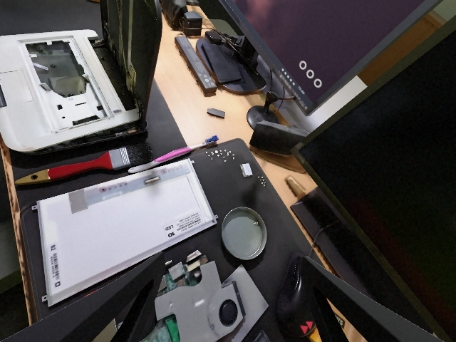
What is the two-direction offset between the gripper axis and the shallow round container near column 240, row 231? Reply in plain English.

Go 1.6 centimetres right and 10.6 centimetres down.

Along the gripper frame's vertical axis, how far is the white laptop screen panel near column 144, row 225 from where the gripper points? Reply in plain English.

Move the gripper 6.9 centimetres down.

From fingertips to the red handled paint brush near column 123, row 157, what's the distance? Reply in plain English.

27.7 centimetres in a straight line.

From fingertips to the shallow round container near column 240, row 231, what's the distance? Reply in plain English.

20.4 centimetres in a straight line.

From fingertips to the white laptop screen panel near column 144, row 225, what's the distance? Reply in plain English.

21.0 centimetres in a straight line.

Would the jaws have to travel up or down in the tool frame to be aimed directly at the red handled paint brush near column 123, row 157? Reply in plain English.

It's up in the gripper's frame.

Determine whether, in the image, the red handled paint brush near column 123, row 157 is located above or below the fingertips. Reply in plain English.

In the image, the red handled paint brush near column 123, row 157 is above the fingertips.

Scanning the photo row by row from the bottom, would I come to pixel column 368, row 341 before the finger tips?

Yes.

